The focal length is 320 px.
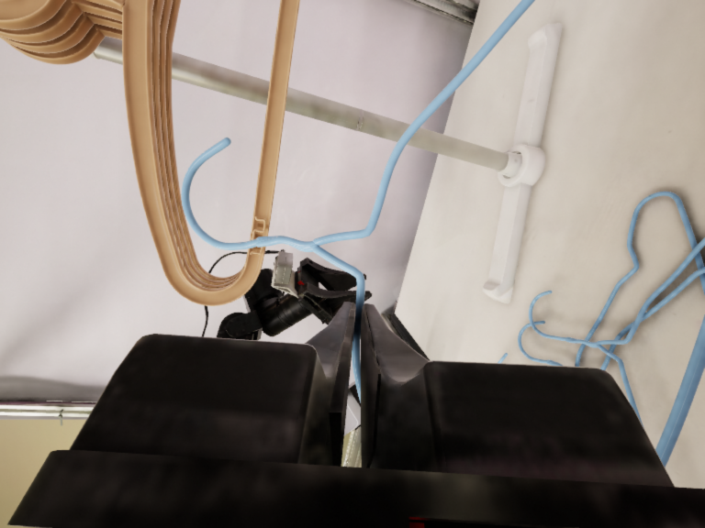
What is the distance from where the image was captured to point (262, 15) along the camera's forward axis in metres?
0.620

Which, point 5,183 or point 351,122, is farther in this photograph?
point 5,183

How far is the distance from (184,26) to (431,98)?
0.523 meters

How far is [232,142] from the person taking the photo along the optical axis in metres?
0.678

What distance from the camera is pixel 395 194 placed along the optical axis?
31.21 inches

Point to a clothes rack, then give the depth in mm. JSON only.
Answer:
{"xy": [523, 169], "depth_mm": 420}

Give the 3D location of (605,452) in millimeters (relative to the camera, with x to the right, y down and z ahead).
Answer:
(22, 17, 28)

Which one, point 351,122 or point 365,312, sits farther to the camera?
point 351,122

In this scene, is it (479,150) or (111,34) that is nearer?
(111,34)

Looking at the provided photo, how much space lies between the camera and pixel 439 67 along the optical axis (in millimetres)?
720

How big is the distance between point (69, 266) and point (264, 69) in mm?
590

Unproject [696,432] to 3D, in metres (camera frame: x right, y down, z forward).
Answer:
(0.267, 0.131, 0.248)

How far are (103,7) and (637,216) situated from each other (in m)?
0.476

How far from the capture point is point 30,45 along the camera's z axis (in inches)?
9.03

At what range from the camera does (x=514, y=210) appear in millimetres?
435

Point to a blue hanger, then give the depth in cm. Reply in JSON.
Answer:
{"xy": [417, 125], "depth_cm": 13.6}

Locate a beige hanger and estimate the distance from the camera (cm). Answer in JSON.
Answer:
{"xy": [160, 219], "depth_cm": 23.8}

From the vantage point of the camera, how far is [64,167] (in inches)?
24.74

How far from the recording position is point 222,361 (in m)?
0.033

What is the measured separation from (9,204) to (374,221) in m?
0.845
